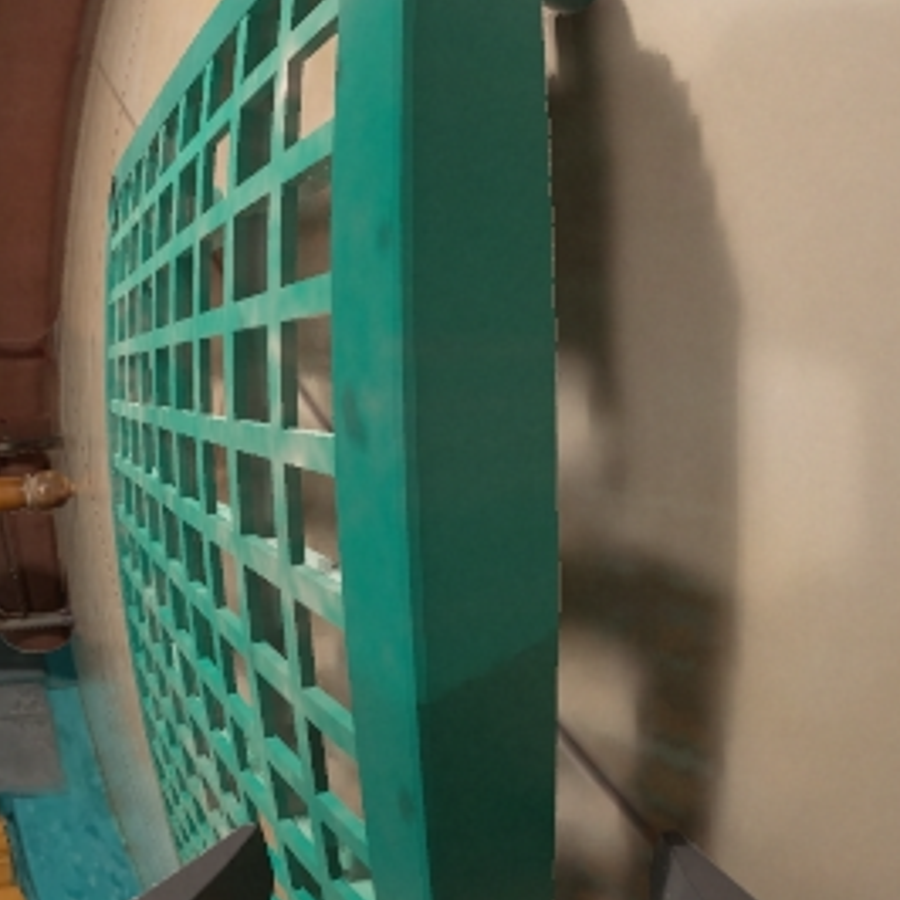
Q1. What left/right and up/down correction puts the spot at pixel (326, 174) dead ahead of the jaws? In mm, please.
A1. left: 19 and up: 107

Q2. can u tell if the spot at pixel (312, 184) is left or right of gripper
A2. left

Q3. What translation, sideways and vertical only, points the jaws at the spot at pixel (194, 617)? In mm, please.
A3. left: 65 and up: 14

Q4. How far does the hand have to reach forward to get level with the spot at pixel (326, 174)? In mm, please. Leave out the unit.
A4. 20

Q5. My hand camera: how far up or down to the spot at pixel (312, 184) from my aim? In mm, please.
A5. up: 106

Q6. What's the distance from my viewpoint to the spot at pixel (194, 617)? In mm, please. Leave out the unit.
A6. 147

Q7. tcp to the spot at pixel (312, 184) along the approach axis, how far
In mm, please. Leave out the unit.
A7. 24

